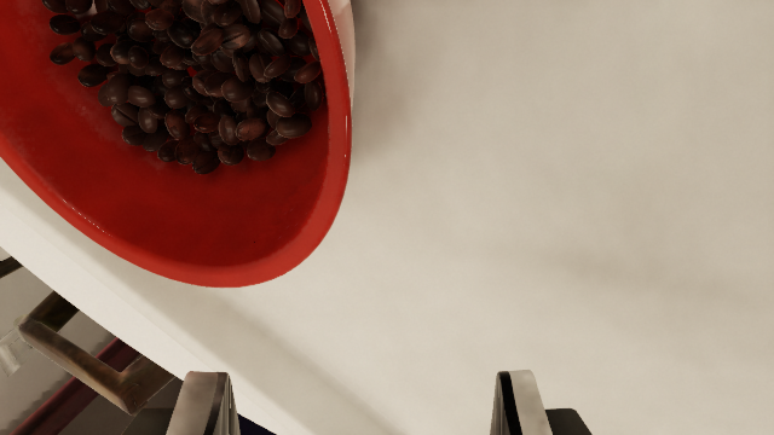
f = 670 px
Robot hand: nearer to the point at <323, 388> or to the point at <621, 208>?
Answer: The point at <621, 208> sits closer.
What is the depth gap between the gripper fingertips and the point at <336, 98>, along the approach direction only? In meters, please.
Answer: I'd say 0.067 meters.
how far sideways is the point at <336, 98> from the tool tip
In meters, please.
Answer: It's 0.008 meters left.
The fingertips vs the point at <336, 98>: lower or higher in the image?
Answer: The fingertips are lower in the image.
